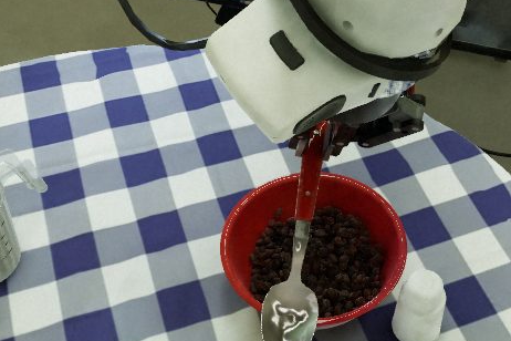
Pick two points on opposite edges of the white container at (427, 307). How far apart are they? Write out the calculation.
Actual span ≈ 4.0 cm
Opposite edges: (397, 302), (443, 314)
Apparent span = sqrt((443 - 397)^2 + (314 - 302)^2) = 48 px
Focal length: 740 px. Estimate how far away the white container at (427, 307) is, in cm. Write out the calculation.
Distance from the camera = focal length * actual span / apparent span = 740 * 4.0 / 48 = 61.7 cm
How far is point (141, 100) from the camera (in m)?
0.832
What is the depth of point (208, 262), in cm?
69.7
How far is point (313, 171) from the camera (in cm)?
56.4
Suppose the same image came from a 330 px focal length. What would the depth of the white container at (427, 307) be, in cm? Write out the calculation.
Distance from the camera = focal length * actual span / apparent span = 330 * 4.0 / 48 = 27.5 cm
